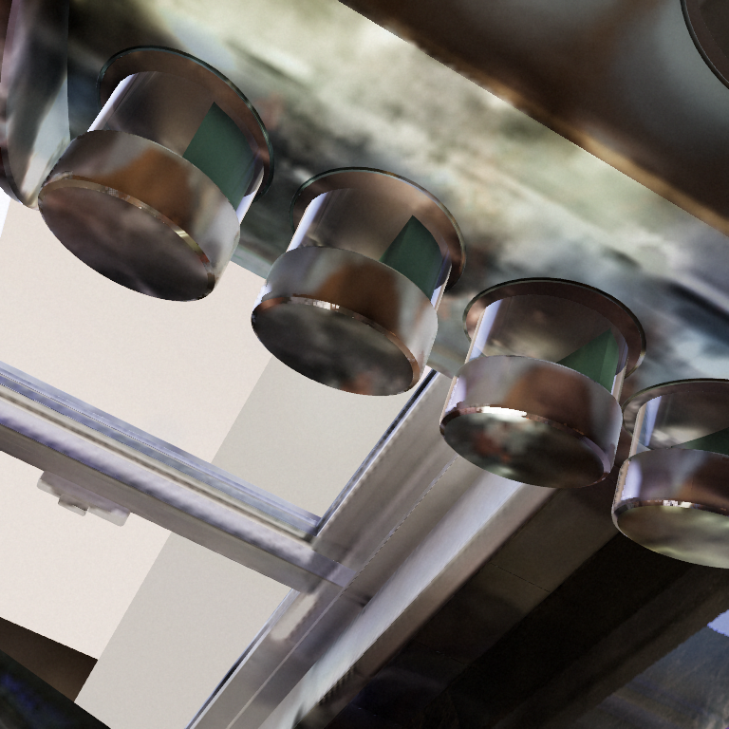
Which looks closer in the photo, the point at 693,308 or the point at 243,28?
the point at 243,28

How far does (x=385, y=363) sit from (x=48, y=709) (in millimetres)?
405

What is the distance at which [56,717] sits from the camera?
18.92 inches

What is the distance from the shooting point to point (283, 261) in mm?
195

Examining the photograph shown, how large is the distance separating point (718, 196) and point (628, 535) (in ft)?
0.347

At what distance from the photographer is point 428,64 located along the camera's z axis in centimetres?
16.6

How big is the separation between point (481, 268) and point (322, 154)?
0.051 metres

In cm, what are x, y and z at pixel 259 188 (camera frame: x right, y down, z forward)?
(-2.8, -4.8, 21.4)

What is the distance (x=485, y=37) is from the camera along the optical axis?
0.548ft

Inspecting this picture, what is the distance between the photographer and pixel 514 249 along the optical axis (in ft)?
0.652

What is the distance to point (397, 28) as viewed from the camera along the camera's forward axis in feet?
0.534

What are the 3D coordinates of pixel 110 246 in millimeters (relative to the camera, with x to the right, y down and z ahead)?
(-62, -29, 193)

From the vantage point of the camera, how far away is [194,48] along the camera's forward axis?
181mm

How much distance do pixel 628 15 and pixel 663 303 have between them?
0.223 ft

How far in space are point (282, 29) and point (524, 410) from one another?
102mm

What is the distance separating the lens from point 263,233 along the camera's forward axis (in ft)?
0.768

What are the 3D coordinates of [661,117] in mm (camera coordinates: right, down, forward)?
(66, -55, 176)

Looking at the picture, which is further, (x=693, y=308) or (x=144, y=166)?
(x=693, y=308)

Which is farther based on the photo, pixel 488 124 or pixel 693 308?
pixel 693 308

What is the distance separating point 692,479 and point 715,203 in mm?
72

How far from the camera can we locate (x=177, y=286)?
0.200 metres
